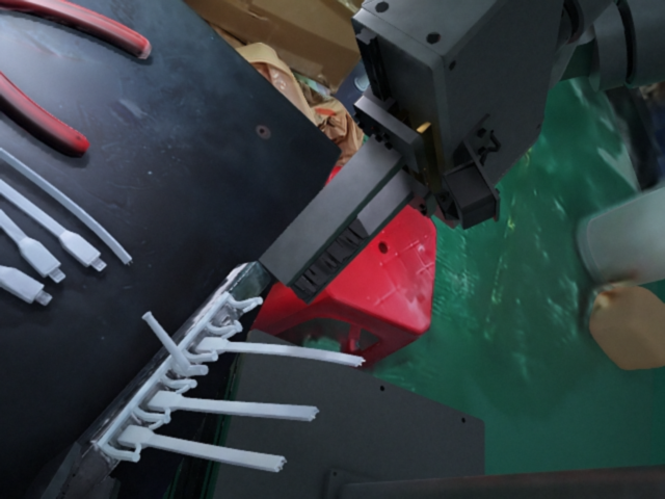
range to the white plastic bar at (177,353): 11.8 inches
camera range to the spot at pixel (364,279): 38.1 inches
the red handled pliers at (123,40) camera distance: 14.8 inches
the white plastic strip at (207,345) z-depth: 12.6 inches
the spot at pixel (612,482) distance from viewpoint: 20.2 inches
